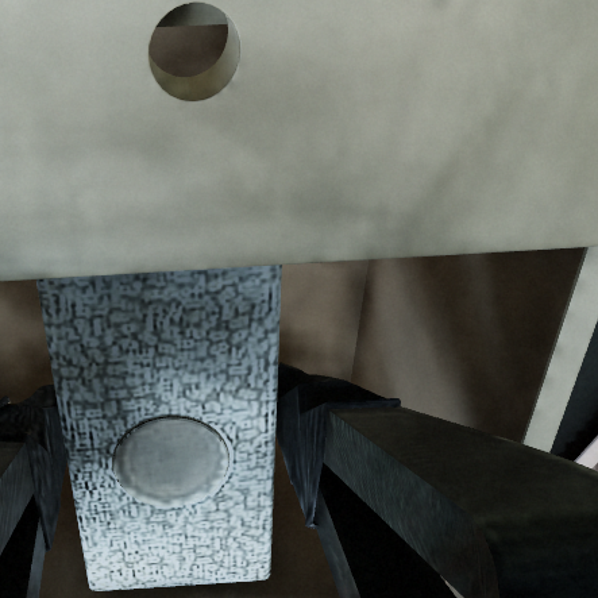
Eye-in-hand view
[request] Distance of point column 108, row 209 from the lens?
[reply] Its depth is about 3.3 in.
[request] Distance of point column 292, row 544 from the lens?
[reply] Its depth is about 6.5 in.
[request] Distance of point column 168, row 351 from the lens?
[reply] Its depth is about 4.8 in.
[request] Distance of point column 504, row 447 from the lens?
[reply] Its depth is about 4.0 in.
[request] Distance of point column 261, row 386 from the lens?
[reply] Its depth is about 5.0 in.
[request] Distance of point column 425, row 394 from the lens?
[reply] Its depth is about 6.6 in.
